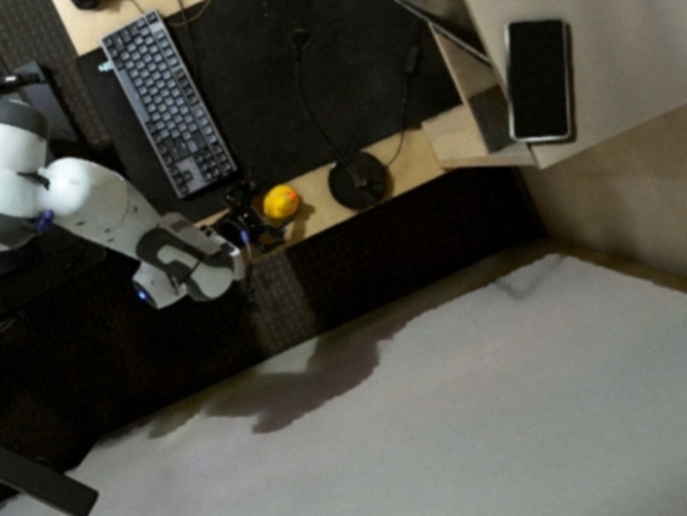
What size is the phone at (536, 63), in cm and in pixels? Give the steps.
True span ~ 14.2 cm
Endpoints: (534, 18), (540, 140)
Span in the image = sqrt((540 - 534)**2 + (140 - 18)**2) = 122 px
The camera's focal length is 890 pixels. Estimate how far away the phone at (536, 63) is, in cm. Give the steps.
Distance from the camera = focal length * true span / span in the image = 890 * 14.2 / 122 = 103.6 cm
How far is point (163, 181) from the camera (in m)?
1.826
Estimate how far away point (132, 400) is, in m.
2.628
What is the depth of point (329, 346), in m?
2.405
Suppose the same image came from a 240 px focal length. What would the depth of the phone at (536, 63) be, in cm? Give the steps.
Distance from the camera = focal length * true span / span in the image = 240 * 14.2 / 122 = 27.9 cm
